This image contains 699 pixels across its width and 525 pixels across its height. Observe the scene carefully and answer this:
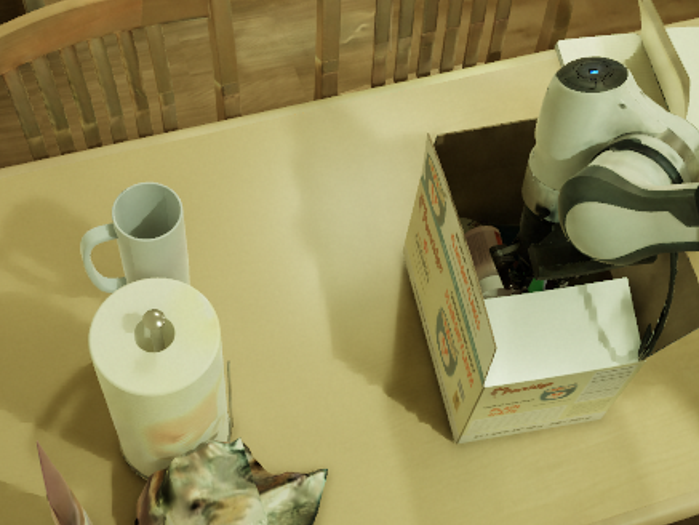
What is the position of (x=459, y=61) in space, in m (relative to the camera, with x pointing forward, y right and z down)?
(2.673, 0.285, -0.518)

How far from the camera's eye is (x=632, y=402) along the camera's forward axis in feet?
4.552

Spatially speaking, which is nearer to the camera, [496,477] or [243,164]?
[496,477]

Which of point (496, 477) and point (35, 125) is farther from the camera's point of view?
point (35, 125)

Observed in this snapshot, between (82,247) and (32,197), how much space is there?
31.2 cm

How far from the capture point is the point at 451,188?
134.8 cm

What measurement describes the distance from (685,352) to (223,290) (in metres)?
0.642

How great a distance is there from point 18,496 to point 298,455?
0.349 m

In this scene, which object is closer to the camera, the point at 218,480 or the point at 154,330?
the point at 154,330

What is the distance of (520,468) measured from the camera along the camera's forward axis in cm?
132.9

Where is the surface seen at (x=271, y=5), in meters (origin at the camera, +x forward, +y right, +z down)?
(2.720, -0.207, -0.678)

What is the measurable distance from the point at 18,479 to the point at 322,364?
1.352 feet

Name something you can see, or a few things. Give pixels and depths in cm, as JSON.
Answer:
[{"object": "crumpled bag", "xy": [247, 514], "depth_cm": 114.2}, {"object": "tall white mug", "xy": [155, 228], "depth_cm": 129.0}]

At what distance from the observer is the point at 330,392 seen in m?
1.359

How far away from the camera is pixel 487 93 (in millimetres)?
1635

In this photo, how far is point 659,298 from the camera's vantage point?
120.5cm

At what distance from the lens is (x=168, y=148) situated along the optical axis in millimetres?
1534

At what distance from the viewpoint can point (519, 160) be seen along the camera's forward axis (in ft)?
4.346
